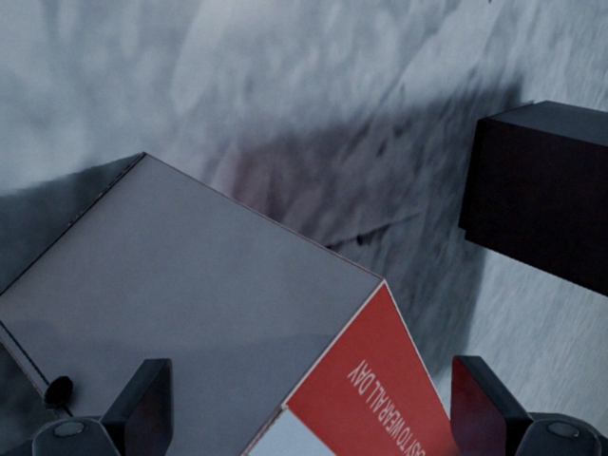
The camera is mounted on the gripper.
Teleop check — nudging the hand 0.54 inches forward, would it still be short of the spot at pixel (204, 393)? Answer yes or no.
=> yes
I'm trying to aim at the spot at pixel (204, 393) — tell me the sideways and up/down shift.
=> left: 1.4 inches, then down: 0.7 inches
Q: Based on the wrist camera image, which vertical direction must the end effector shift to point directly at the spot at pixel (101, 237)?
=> up
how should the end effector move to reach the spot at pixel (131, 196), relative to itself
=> left: 3.4 inches, then up: 1.7 inches, then forward: 5.0 inches
